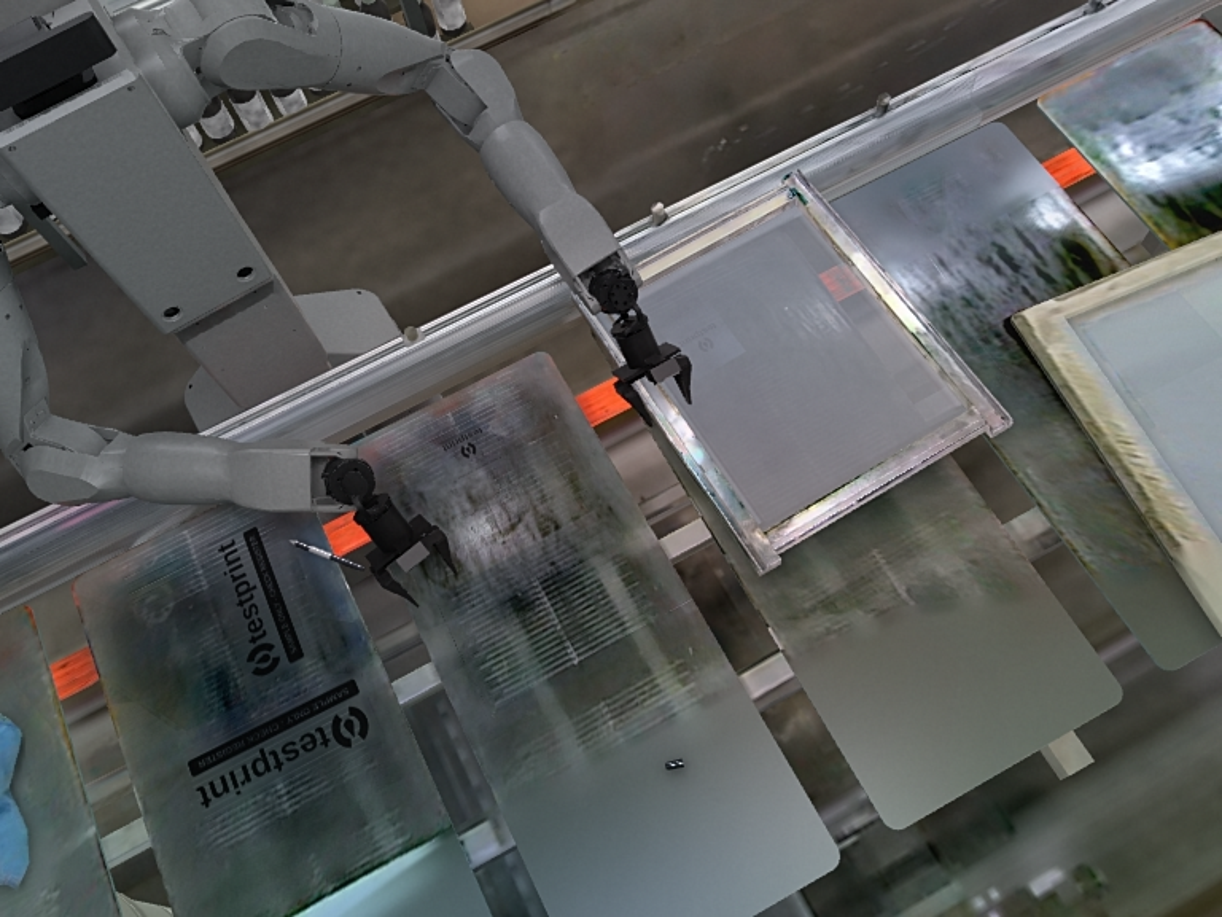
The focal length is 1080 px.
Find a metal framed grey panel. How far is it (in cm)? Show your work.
Position in the image: (802, 349)
Edge pixels: (671, 447), (903, 292)
Span in the image = √((903 − 671)² + (447 − 292)²) = 279 px
Physical span ≈ 47.4 cm
Depth = focal length × physical span ÷ span in the image = 1080 × 47.4 ÷ 279 = 183.5 cm
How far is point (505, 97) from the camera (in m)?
1.69
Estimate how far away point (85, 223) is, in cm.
136.9
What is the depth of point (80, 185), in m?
1.32
